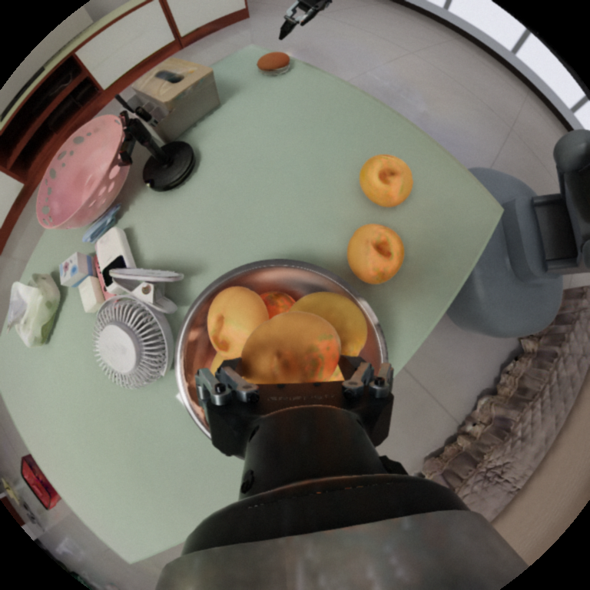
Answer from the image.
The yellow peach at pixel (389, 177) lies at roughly 0.33 meters from the camera.
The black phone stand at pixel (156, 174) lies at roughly 0.38 meters from the camera.
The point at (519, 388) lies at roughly 0.57 meters from the camera.
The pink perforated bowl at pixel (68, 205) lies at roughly 0.37 meters from the camera.
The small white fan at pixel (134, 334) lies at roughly 0.31 meters from the camera.
